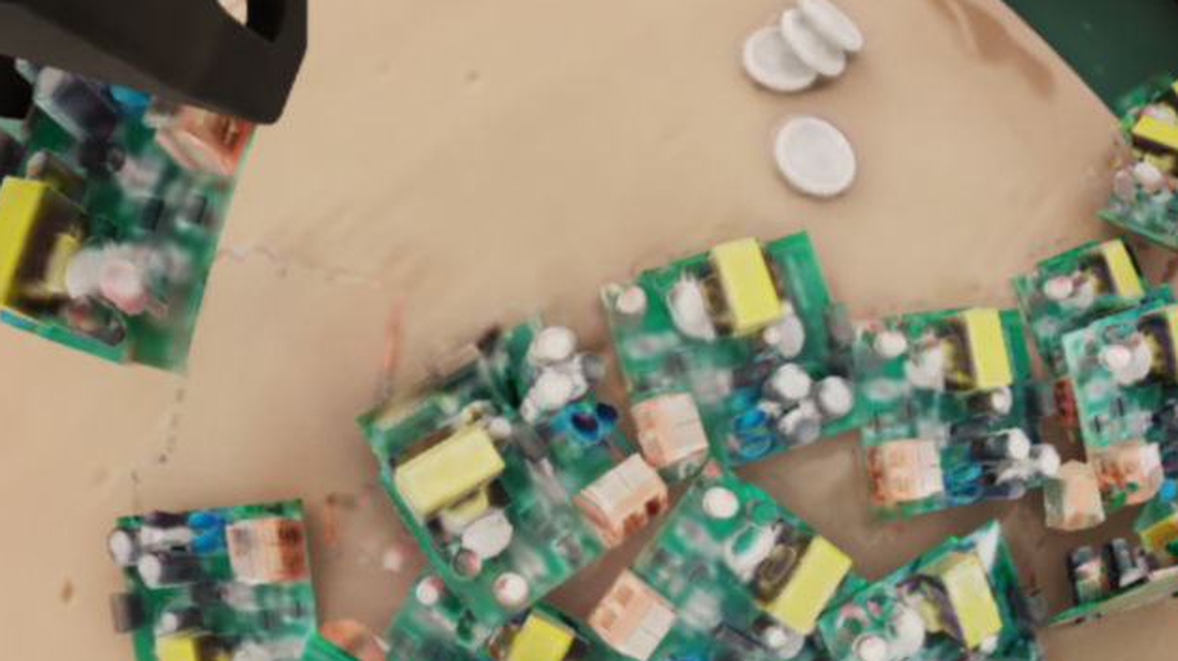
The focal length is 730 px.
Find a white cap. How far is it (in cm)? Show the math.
Pixel: (826, 170)
Edge pixels: (784, 125), (845, 186)
Size in the image = sqrt((845 - 784)^2 + (186 - 125)^2) = 86 px
Physical size ≈ 2.0 cm
Depth = focal length * physical size / size in the image = 730 * 2.0 / 86 = 17.0 cm
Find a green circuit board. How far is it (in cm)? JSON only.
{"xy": [89, 191], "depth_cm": 8.5}
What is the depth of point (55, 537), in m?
0.12
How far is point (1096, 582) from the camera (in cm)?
12.8
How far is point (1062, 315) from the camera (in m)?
0.17
